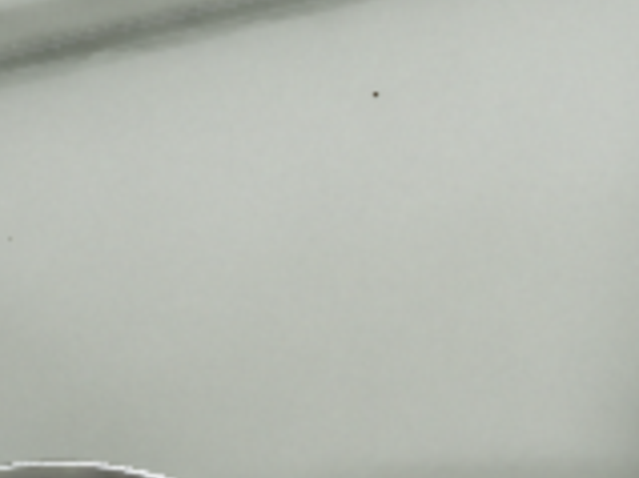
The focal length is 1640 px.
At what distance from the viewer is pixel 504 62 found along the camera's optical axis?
0.328 metres

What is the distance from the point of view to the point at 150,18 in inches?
12.37

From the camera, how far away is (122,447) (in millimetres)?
308

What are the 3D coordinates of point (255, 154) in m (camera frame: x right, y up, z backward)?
(-0.013, 0.016, -0.318)

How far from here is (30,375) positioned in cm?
30.6

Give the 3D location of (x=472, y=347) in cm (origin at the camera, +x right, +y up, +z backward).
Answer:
(2.9, -2.1, -32.0)

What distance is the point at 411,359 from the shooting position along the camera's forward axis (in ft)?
1.044

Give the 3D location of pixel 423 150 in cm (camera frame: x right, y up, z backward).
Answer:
(2.0, 1.7, -32.3)

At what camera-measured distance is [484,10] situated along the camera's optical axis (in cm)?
32.8

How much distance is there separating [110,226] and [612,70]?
10.2 centimetres

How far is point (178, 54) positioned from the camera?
318 millimetres

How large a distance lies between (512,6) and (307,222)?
5.8 centimetres

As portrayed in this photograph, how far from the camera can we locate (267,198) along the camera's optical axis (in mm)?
317

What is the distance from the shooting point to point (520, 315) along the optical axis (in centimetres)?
32.3
